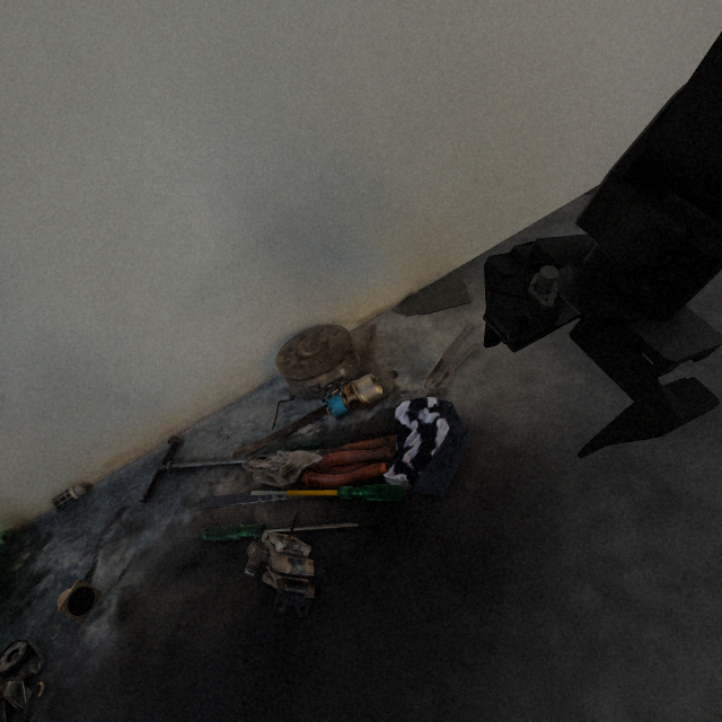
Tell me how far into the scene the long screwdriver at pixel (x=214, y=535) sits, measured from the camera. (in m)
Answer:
0.659 m
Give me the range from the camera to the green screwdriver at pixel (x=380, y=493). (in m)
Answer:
0.630 m
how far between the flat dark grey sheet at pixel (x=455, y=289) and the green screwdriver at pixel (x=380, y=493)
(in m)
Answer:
0.537 m
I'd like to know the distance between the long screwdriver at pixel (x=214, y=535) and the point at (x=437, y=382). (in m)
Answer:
0.422 m
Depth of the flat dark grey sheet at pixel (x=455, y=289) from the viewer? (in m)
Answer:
1.007 m
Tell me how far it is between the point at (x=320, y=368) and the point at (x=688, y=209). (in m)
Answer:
0.640 m
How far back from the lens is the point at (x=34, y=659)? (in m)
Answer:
0.587 m
